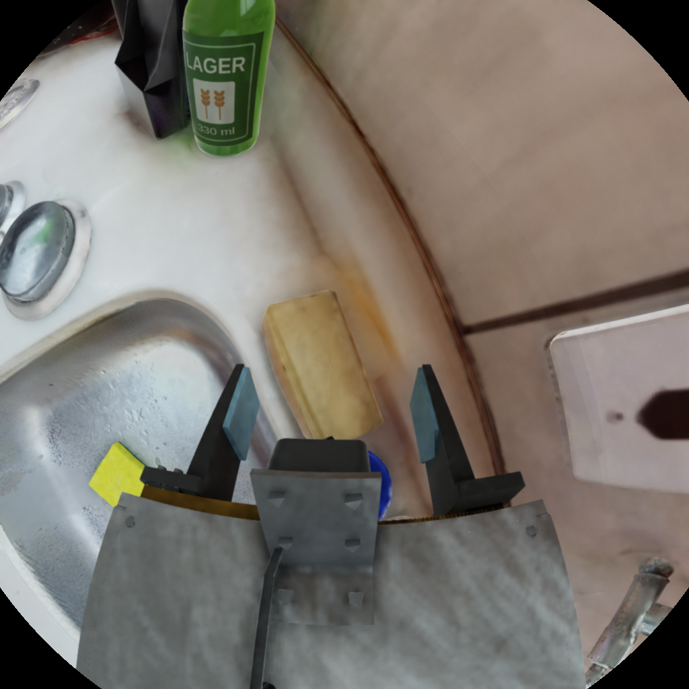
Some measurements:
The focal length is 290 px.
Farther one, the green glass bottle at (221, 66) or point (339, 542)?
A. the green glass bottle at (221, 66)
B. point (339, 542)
A. the green glass bottle at (221, 66)
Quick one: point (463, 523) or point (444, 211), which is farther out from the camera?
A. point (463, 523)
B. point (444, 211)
B. point (444, 211)
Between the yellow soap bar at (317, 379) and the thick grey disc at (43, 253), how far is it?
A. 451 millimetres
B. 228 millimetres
B. 228 millimetres
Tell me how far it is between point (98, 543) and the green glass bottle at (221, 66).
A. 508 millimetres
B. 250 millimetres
A. 508 millimetres
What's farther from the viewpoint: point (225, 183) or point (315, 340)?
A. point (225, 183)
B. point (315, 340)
A. point (225, 183)
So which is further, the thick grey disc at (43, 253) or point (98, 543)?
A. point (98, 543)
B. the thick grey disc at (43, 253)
A. point (98, 543)
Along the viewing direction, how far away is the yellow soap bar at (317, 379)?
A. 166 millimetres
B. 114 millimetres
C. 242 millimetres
A. 166 millimetres
